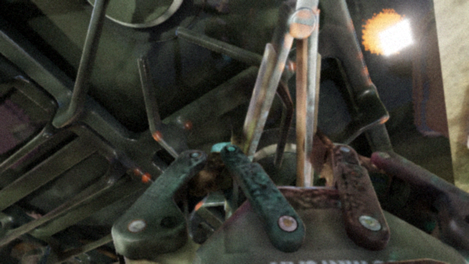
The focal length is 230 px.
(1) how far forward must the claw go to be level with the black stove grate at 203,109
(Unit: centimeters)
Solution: The approach depth from the fingertips to the black stove grate at 203,109 is about 3.7 centimeters.
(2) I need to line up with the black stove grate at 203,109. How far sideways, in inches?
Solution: Taken left-right from the claw, the black stove grate at 203,109 is located 2.1 inches left.
